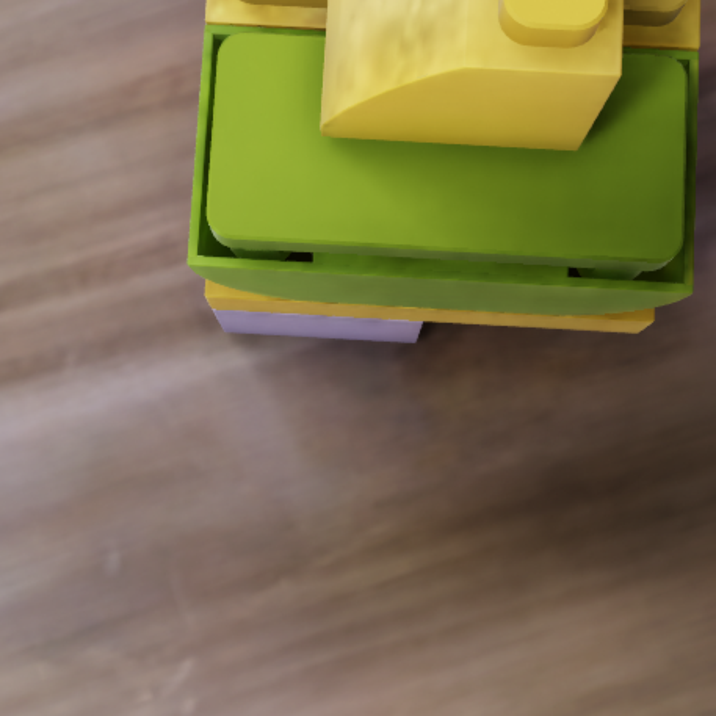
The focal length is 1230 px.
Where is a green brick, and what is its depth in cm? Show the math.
Pixel: (267, 144)
Opposite edges: (194, 159), (695, 187)
Apparent size = sqrt((695 - 194)^2 + (187 - 159)^2) = 502 px
Actual size ≈ 6.3 cm
Depth = focal length * actual size / apparent size = 1230 * 6.3 / 502 = 15.4 cm
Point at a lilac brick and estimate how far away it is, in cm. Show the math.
Pixel: (227, 317)
Opposite edges: (217, 320), (419, 332)
Apparent size = sqrt((419 - 217)^2 + (332 - 320)^2) = 202 px
Actual size ≈ 3.2 cm
Depth = focal length * actual size / apparent size = 1230 * 3.2 / 202 = 19.5 cm
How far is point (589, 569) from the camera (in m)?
0.20
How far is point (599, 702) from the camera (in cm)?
19.7
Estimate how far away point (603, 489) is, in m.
0.20
